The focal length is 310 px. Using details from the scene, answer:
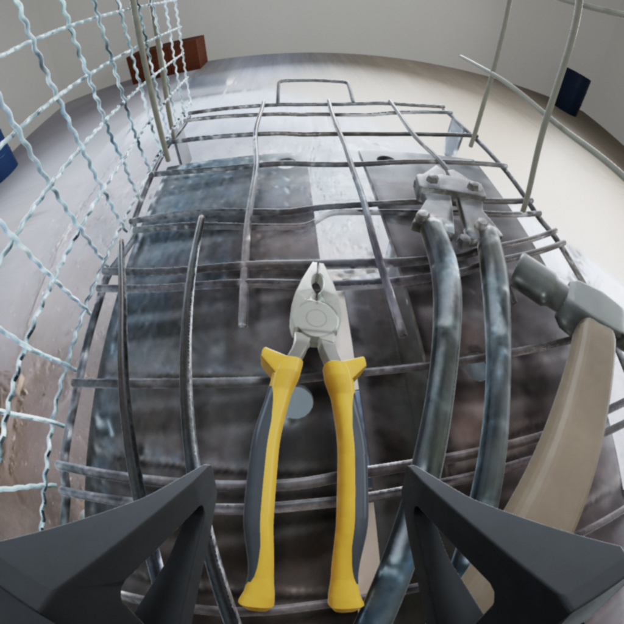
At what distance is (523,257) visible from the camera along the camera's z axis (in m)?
0.18

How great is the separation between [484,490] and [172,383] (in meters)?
0.17

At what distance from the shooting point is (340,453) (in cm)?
13.8

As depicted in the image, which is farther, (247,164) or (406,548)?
(247,164)

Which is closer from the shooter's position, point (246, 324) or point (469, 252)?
point (246, 324)

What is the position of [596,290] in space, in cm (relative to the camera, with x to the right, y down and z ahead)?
(20.6, -1.6, 16.0)

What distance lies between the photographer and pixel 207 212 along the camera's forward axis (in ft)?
0.82

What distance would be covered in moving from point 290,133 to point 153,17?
220 millimetres

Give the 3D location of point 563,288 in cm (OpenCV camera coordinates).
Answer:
(17.6, -1.6, 17.0)

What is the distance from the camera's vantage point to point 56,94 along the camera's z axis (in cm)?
10.3

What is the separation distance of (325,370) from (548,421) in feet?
0.42

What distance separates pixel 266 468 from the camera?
125 mm

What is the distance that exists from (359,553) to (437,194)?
0.25m

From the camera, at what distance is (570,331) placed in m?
0.17

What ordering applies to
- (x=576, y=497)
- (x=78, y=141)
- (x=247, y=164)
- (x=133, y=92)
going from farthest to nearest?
(x=247, y=164) → (x=133, y=92) → (x=78, y=141) → (x=576, y=497)

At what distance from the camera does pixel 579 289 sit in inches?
6.45

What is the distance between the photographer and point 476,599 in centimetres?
7.3
